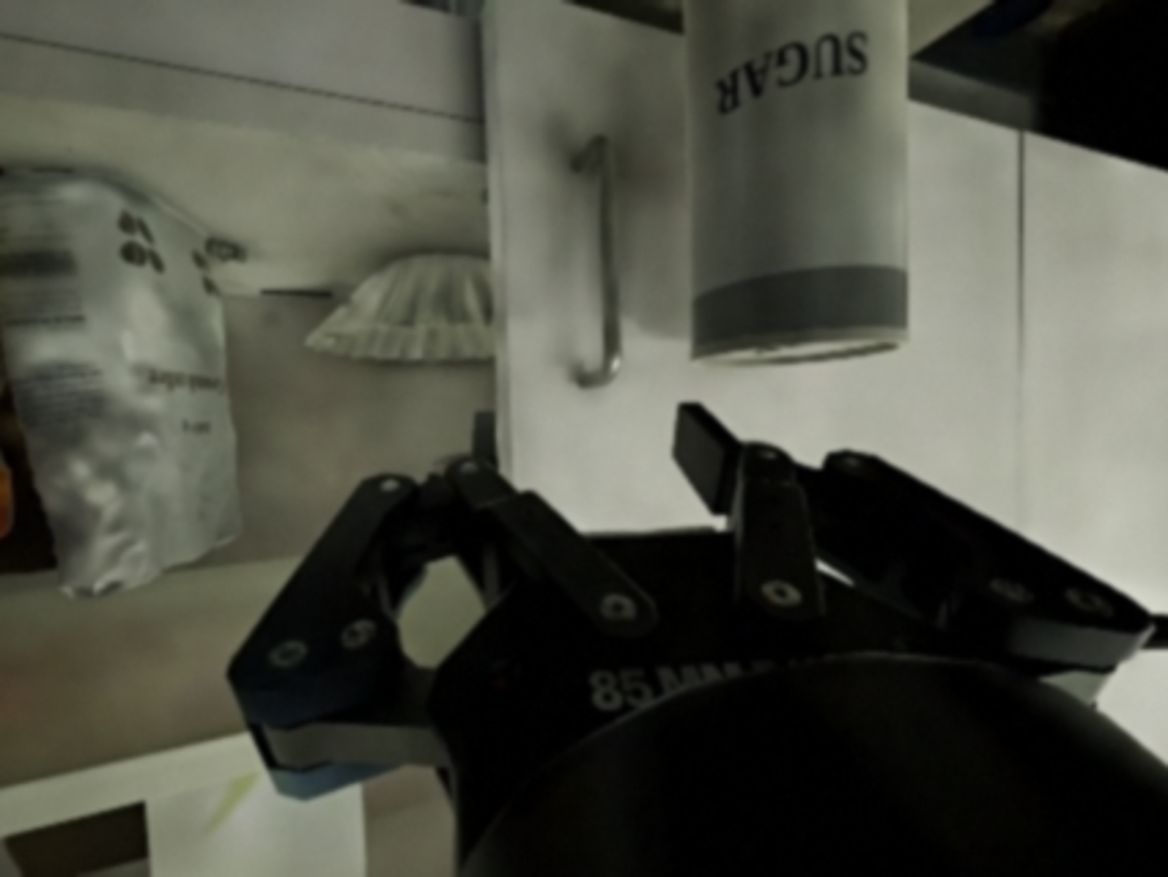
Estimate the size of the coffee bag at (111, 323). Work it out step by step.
Physical span ~ 19.4 cm
Endpoints: (77, 170), (166, 566)
Span in pixels = sqrt((166 - 77)**2 + (566 - 170)**2) = 406 px
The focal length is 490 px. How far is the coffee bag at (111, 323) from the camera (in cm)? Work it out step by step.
Distance from the camera = focal length * physical span / span in pixels = 490 * 19.4 / 406 = 23.4 cm
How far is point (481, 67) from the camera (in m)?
0.235
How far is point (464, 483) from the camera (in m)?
0.113
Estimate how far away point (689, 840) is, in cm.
3.2
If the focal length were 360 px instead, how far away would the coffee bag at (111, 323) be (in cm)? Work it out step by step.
Distance from the camera = focal length * physical span / span in pixels = 360 * 19.4 / 406 = 17.2 cm
